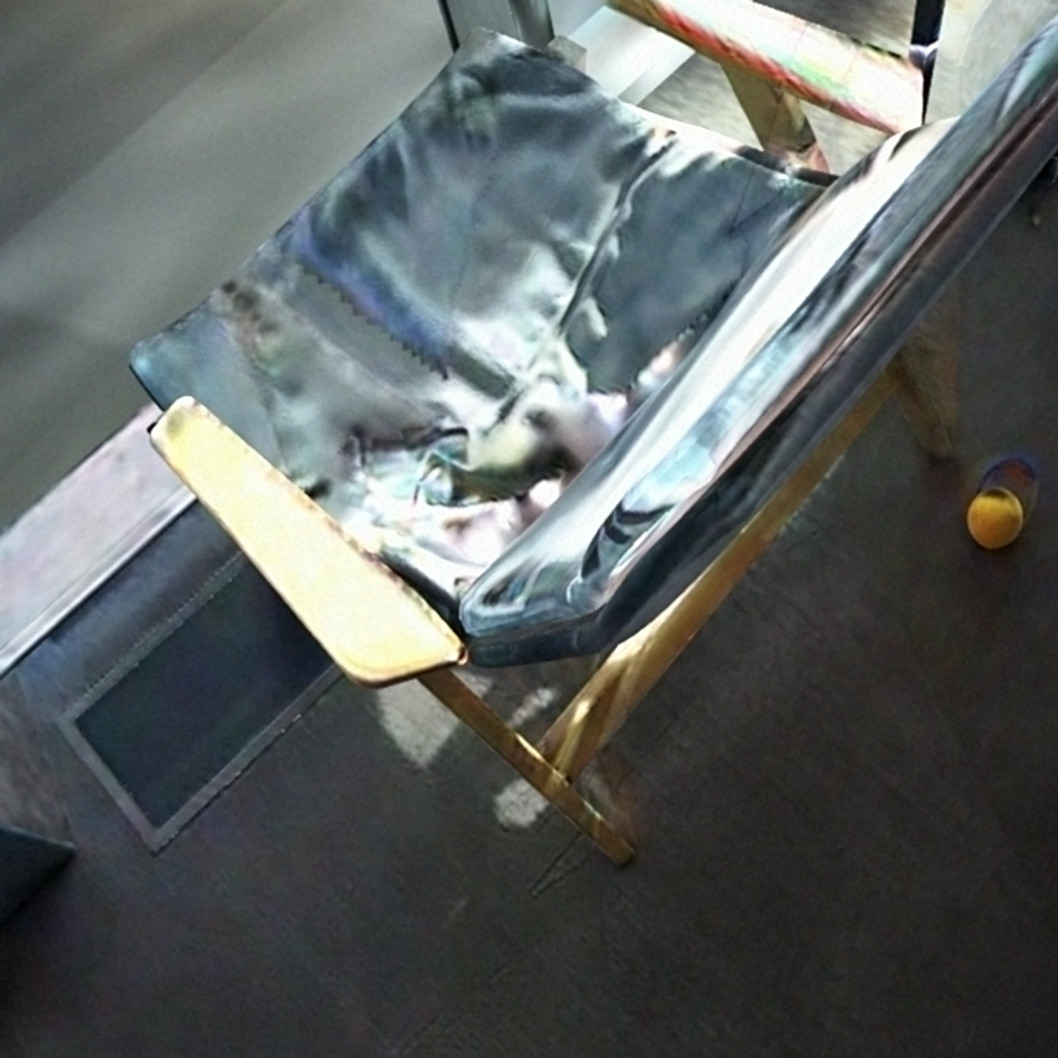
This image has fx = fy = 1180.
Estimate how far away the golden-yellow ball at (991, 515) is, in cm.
140.8
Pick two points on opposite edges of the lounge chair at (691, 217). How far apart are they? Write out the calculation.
Actual size ~ 73.9 cm
Opposite edges: (465, 40), (935, 409)
Size in the image = sqrt((935 - 465)**2 + (409 - 40)**2) = 598 px
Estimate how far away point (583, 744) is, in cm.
130.4
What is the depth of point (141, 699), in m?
1.572
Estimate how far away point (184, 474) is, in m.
1.045
